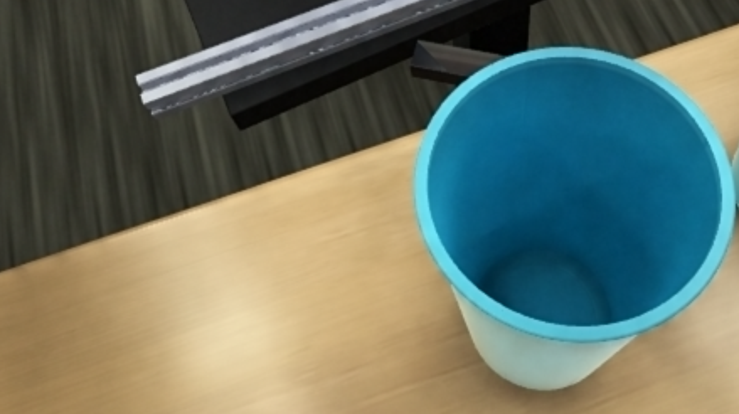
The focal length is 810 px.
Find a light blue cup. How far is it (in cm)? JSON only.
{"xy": [558, 204], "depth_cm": 28.5}
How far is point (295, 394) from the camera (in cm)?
30.5
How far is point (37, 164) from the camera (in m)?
1.53
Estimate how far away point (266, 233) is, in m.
0.34
